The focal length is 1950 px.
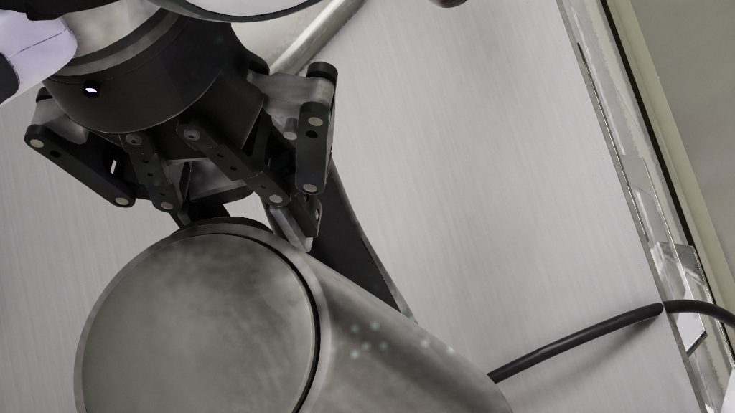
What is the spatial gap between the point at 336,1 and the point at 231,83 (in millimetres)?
549

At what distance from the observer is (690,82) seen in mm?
2206

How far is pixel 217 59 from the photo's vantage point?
2.370 ft

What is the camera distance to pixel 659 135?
2.140 meters

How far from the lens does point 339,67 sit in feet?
4.192

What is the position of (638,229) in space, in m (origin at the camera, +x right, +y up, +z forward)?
(0.163, -0.014, 1.174)

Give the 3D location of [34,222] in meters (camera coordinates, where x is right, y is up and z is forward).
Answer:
(-0.225, -0.011, 1.316)

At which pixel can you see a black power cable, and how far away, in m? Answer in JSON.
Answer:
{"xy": [634, 316], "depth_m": 1.125}

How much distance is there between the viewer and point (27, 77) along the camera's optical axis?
2.213ft

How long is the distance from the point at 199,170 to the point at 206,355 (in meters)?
0.087

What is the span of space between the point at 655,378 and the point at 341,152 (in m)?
0.262

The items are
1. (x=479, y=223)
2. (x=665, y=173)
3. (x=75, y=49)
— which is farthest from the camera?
(x=665, y=173)

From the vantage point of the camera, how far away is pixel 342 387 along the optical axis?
0.765 meters

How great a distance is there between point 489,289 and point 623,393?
0.109m

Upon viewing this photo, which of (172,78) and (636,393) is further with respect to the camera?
(636,393)

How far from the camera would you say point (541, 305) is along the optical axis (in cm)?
116.4

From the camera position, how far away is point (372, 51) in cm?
127.4

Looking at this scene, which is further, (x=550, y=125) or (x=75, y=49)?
(x=550, y=125)
